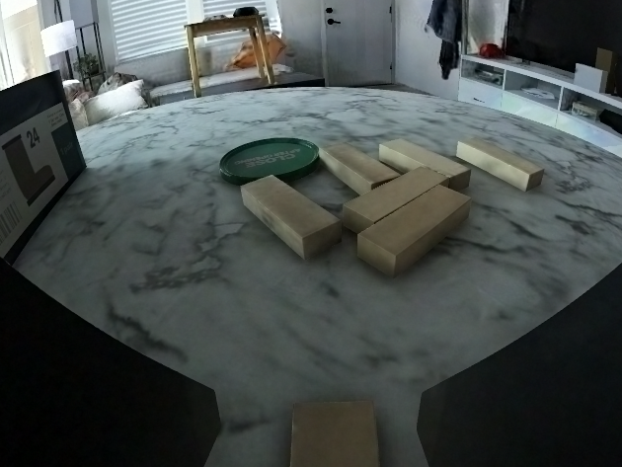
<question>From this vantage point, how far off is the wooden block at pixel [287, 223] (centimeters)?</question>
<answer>17.7 centimeters.</answer>
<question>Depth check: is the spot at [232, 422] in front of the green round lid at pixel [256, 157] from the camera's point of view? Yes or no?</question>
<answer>yes</answer>
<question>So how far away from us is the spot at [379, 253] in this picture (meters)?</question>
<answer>Depth: 0.157 meters.</answer>
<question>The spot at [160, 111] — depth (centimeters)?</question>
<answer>It's about 51.2 centimeters away.</answer>
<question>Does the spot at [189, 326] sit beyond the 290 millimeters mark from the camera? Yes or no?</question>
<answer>no</answer>
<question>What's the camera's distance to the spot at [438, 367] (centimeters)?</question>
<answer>Roughly 11.6 centimeters from the viewpoint.</answer>
